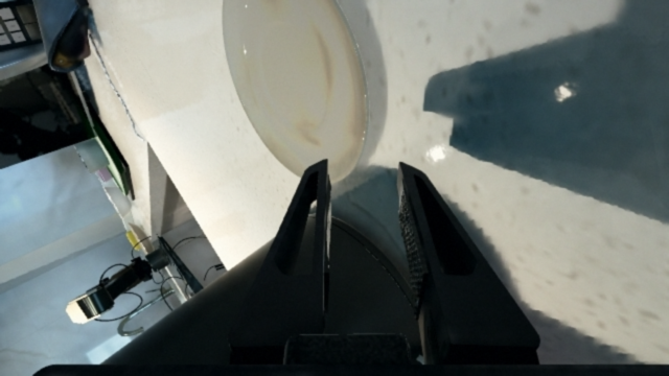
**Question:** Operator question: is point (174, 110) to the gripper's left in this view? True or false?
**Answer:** True.

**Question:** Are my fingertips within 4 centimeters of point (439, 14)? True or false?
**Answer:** False.

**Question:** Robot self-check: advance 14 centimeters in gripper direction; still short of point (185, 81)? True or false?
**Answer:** True.

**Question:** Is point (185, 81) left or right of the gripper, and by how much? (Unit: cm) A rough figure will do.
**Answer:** Left: 14 centimeters.

